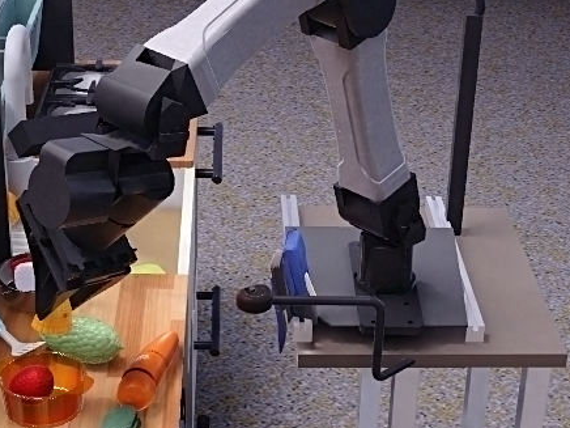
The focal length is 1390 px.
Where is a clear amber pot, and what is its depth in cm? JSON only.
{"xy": [69, 373], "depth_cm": 137.4}
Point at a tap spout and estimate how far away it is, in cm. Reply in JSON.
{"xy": [15, 63], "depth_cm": 163.7}
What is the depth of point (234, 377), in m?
2.389
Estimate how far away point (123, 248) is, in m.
1.293
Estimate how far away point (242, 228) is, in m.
2.892
